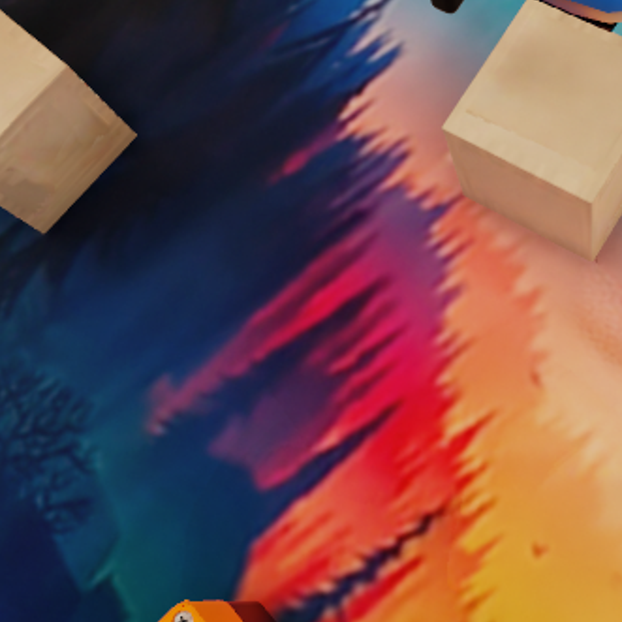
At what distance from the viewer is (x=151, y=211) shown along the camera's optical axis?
0.402 metres

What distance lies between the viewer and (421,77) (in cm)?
38.4

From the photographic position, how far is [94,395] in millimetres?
385

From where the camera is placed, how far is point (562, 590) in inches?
12.29

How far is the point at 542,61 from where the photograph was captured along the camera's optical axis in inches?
12.06

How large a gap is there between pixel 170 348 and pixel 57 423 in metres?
0.054

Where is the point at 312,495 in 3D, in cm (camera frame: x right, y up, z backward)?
(0.2, -6.8, -34.7)

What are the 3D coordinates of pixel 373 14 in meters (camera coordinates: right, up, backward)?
(0.028, 0.130, -0.400)

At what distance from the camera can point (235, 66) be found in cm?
41.2

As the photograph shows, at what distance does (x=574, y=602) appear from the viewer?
1.017ft

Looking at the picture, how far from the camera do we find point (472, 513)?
0.328 meters

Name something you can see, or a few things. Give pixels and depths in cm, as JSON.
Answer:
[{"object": "wooden block", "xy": [553, 106], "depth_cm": 30.1}]

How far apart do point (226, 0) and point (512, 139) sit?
181 millimetres
